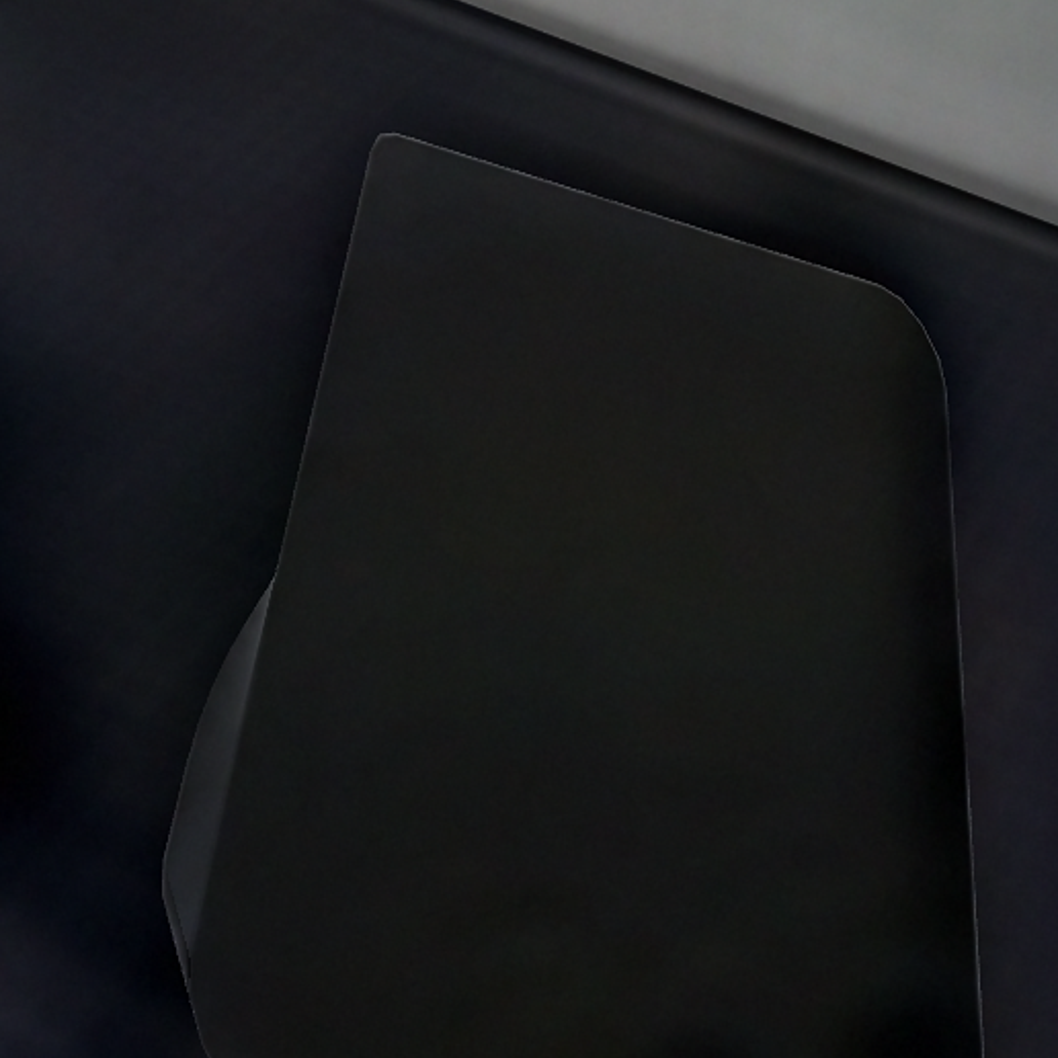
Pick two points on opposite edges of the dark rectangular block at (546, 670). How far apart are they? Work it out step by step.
Physical span ~ 8.0 cm
Opposite edges: (258, 604), (967, 768)
Span in the image = sqrt((967 - 258)**2 + (768 - 604)**2) = 728 px
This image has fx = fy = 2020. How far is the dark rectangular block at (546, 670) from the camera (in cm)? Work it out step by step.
Depth = focal length * physical span / span in the image = 2020 * 8.0 / 728 = 22.2 cm
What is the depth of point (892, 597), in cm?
23.0
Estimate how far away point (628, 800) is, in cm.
21.2
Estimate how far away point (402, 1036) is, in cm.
19.4
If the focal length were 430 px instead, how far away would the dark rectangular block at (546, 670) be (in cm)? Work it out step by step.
Depth = focal length * physical span / span in the image = 430 * 8.0 / 728 = 4.7 cm
